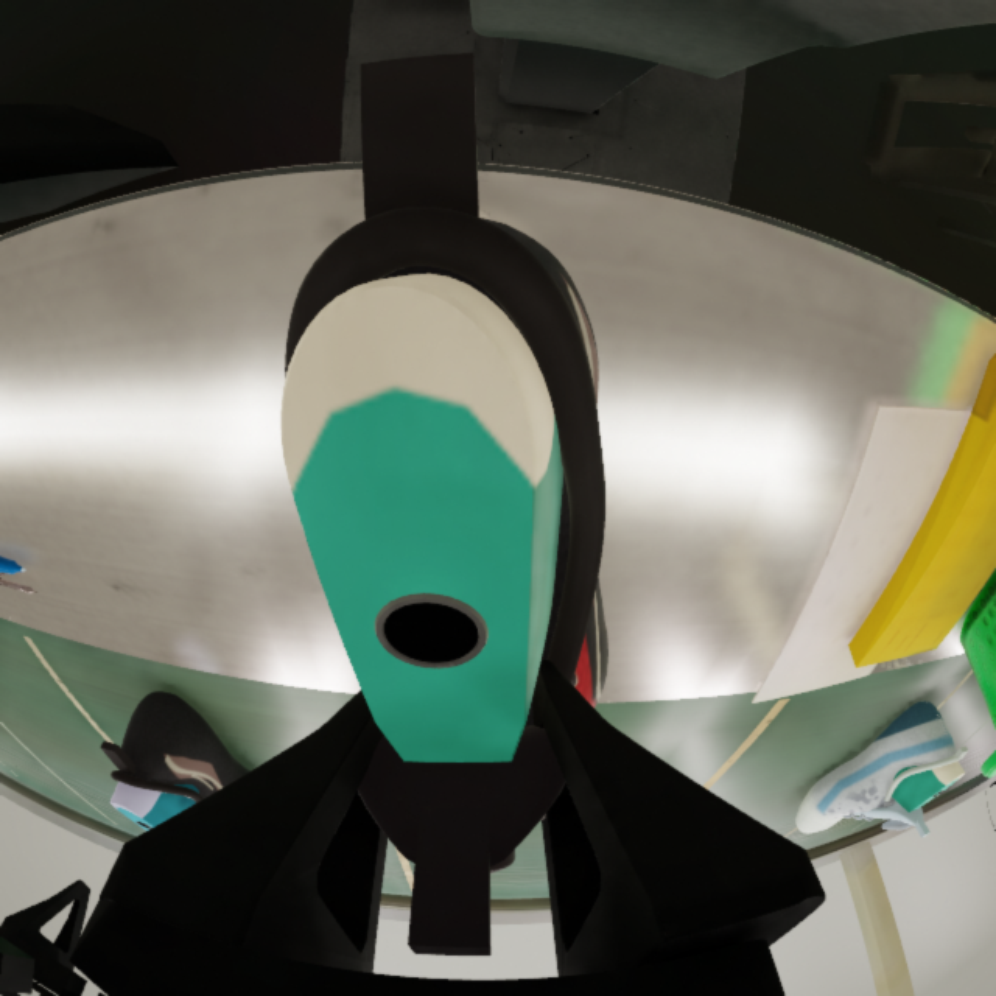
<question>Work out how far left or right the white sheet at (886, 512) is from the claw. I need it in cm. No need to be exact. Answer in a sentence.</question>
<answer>Measured sideways from the fingers, the position of the white sheet at (886, 512) is 18 cm to the right.</answer>
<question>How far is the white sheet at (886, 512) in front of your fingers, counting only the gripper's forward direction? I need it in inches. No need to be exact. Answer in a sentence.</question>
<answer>Looking down the gripper's axis, the fingertips are behind the white sheet at (886, 512) by 3 in.</answer>
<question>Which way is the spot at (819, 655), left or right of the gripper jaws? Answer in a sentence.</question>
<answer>For alignment with the spot at (819, 655), the direction of travel is right.</answer>
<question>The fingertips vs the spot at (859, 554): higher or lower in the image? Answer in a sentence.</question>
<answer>In the image, the fingertips appear lower than the spot at (859, 554).</answer>
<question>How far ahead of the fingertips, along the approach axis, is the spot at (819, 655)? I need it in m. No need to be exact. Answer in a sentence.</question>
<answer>Counting only the direction the gripper points, the spot at (819, 655) is ahead of the jaw tips by 0.09 m.</answer>
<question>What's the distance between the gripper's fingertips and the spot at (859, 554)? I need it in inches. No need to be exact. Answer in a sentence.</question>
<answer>Measured from the fingertips, the spot at (859, 554) is 8 in away.</answer>
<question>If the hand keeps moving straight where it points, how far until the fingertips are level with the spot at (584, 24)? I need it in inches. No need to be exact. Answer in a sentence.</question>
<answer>Only counting the approach direction, the spot at (584, 24) is forward of the fingertip plane by 7 in.</answer>
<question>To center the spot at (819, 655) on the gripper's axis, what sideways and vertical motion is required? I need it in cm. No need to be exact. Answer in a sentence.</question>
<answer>The sideways and vertical offset from the gripper's axis to the spot at (819, 655) is 19 cm to the right and 9 cm down.</answer>
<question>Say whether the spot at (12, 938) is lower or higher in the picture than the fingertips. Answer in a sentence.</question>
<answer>The spot at (12, 938) is lower in the picture.</answer>
